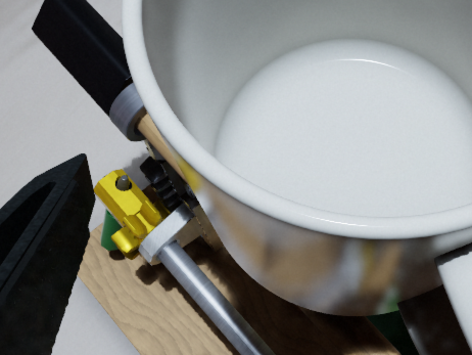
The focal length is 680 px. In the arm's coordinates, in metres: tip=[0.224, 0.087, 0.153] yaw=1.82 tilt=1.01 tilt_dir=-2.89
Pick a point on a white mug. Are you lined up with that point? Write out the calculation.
White mug: pixel (421, 76)
Spot straight below the gripper: (339, 268)
Error right in the picture ≈ 0.026 m
Error up in the picture ≈ 0.061 m
Picture right, in the arm's axes = (cos(yaw), sin(yaw)) = (cos(1.82), sin(1.82)) = (-0.247, 0.969)
Picture up, in the arm's axes = (-sin(yaw), cos(yaw)) = (-0.969, -0.247)
Move = error right × picture right + error up × picture up = 0.026 × (-0.247, 0.969) + 0.061 × (-0.969, -0.247) = (-0.066, 0.010) m
New position = tip + move = (0.224, 0.087) + (-0.066, 0.010) = (0.158, 0.097) m
Length of the move = √((-0.066)² + 0.010²) = 0.067 m
Lined up (within 0.02 m)? 0.067 ≥ 0.02, so no
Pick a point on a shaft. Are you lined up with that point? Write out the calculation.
Shaft: pixel (253, 352)
Spot straight below the gripper: (339, 268)
Error right in the picture ≈ -0.031 m
Error up in the picture ≈ -0.013 m
Picture right, in the arm's axes = (cos(yaw), sin(yaw)) = (cos(1.82), sin(1.82)) = (-0.247, 0.969)
Picture up, in the arm's axes = (-sin(yaw), cos(yaw)) = (-0.969, -0.247)
Move = error right × picture right + error up × picture up = -0.031 × (-0.247, 0.969) + (-0.013) × (-0.969, -0.247) = (0.020, -0.027) m
New position = tip + move = (0.224, 0.087) + (0.020, -0.027) = (0.244, 0.060) m
Length of the move = √(0.020² + (-0.027)²) = 0.034 m
Lined up (within 0.02 m)? 0.034 ≥ 0.02, so no
